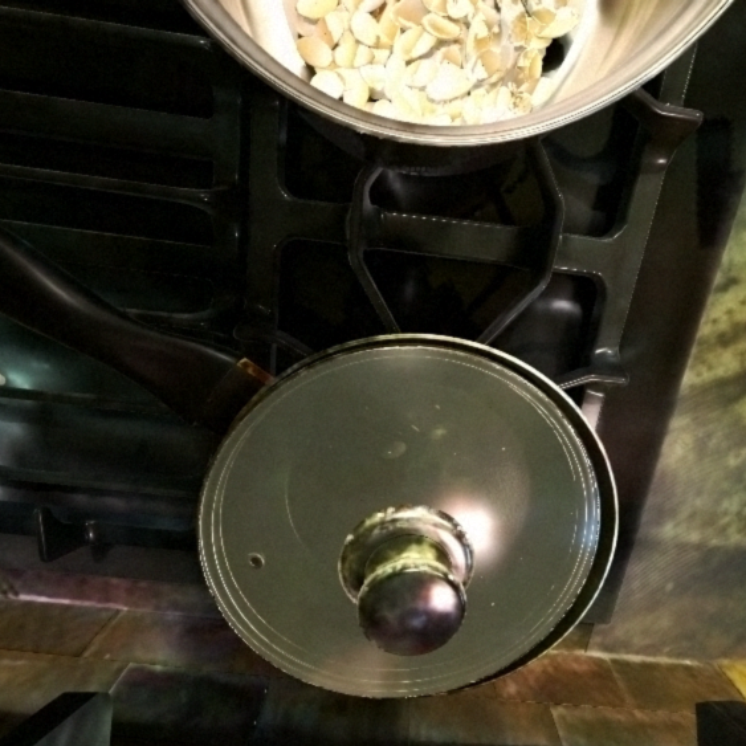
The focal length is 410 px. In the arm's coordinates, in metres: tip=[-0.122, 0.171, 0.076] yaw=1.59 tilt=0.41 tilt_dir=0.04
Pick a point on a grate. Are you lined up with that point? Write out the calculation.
Grate: at (268, 153)
Where the gripper would land: (403, 454)
Offset right in the picture ~ -0.072 m
Offset up in the picture ~ 0.135 m
Picture right, in the arm's axes = (cos(yaw), sin(yaw)) = (cos(1.59), sin(1.59)) = (-0.019, 1.000)
Picture up, in the arm's axes = (-sin(yaw), cos(yaw)) = (-1.000, -0.019)
Move = offset right * picture right + offset up * picture up = -0.072 * (-0.019, 1.000) + 0.135 * (-1.000, -0.019) = (-0.134, -0.075) m
Target = tip + move = (-0.122, 0.171) + (-0.134, -0.075) = (-0.256, 0.096) m
Distance to move = sqrt((-0.134)**2 + (-0.075)**2) = 0.154 m
Lined up (within 0.02 m)? 0.154 >= 0.02, so no
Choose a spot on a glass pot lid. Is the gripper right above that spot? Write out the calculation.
Glass pot lid: at (435, 532)
Where the gripper would land: (403, 454)
Offset right in the picture ~ 0.013 m
Offset up in the picture ~ -0.032 m
Picture right, in the arm's axes = (cos(yaw), sin(yaw)) = (cos(1.59), sin(1.59)) = (-0.019, 1.000)
Picture up, in the arm's axes = (-sin(yaw), cos(yaw)) = (-1.000, -0.019)
Move = offset right * picture right + offset up * picture up = 0.013 * (-0.019, 1.000) + (-0.032) * (-1.000, -0.019) = (0.032, 0.014) m
Target = tip + move = (-0.122, 0.171) + (0.032, 0.014) = (-0.090, 0.185) m
Distance to move = sqrt(0.032**2 + 0.014**2) = 0.035 m
Lined up (within 0.02 m)? 0.035 >= 0.02, so no
